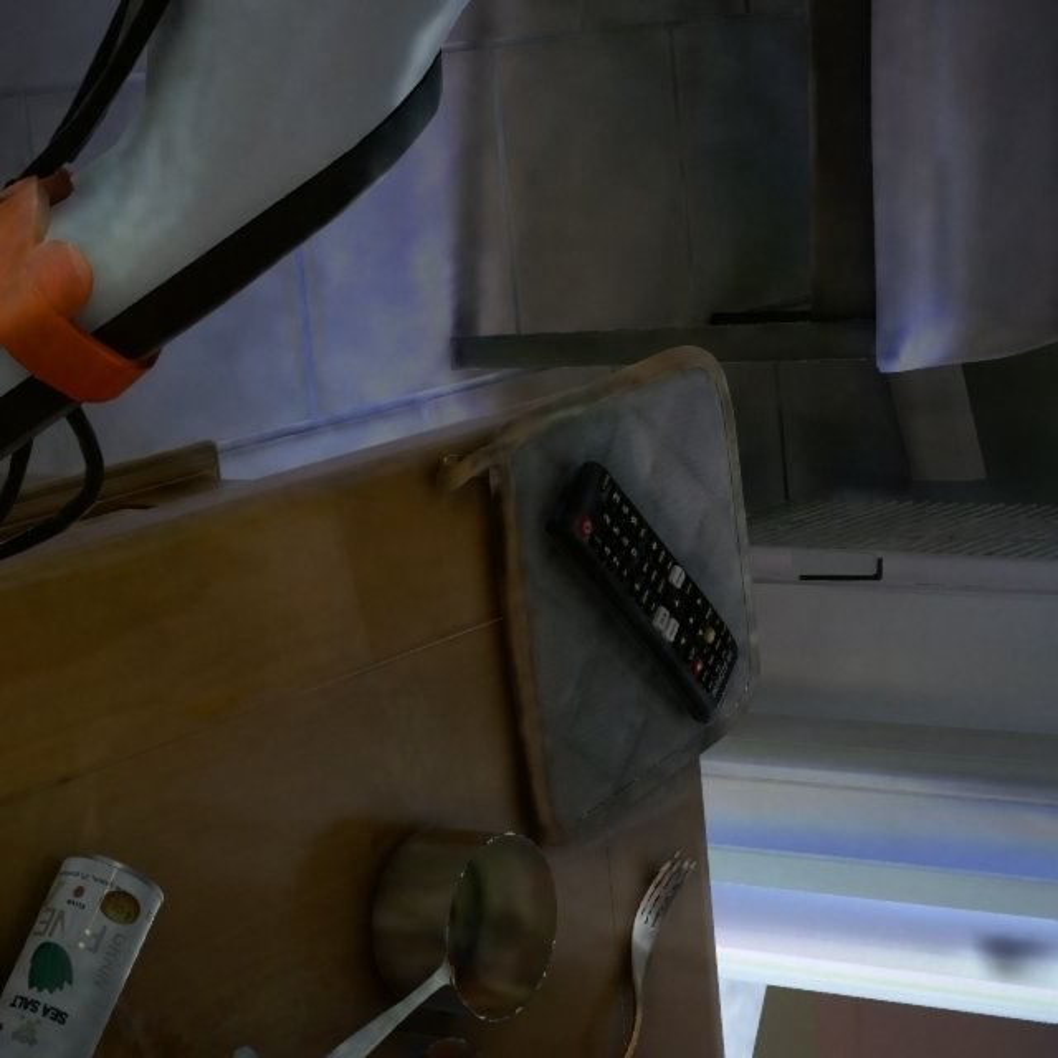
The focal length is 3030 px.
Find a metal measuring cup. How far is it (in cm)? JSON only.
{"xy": [419, 908], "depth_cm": 132.1}
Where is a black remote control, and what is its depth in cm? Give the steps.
Location: (619, 552)
Opposite edges: (615, 617), (681, 565)
Size in pixels = √((681 - 615)² + (617 - 565)²) = 84 px
True size ≈ 4.3 cm
Depth = focal length · true size / size in pixels = 3030 · 4.3 / 84 = 155.1 cm
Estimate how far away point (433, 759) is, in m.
1.372
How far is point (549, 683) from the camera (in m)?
1.424
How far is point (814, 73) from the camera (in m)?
2.606
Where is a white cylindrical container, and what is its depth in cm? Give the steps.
Location: (70, 997)
Opposite edges: (25, 943), (122, 987)
Size in pixels = √((122 - 25)² + (987 - 943)²) = 107 px
True size ≈ 4.0 cm
Depth = focal length · true size / size in pixels = 3030 · 4.0 / 107 = 113.3 cm
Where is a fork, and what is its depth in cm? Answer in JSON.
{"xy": [640, 966], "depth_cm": 151.0}
